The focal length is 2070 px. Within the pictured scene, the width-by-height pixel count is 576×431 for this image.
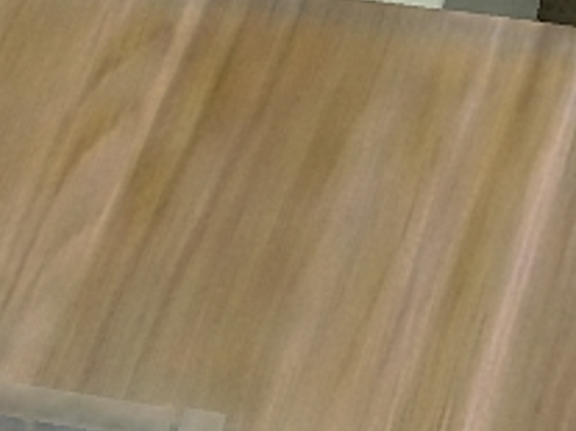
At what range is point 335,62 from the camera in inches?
33.76

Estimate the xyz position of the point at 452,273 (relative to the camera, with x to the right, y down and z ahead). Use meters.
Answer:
(0.063, 0.022, 0.791)

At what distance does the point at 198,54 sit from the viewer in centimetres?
87.4

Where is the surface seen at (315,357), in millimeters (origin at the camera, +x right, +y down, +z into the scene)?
(11, 54, 782)

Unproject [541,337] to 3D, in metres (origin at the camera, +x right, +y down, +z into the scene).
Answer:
(0.094, 0.046, 0.768)

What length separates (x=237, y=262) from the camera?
31.96 inches

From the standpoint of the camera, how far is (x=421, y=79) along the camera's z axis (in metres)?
0.845

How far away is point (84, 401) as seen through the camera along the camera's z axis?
2.591 feet

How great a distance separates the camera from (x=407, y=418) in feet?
2.493

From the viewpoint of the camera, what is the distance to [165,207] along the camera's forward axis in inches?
32.80

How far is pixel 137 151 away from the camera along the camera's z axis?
85.1 centimetres

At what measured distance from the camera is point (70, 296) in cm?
81.8
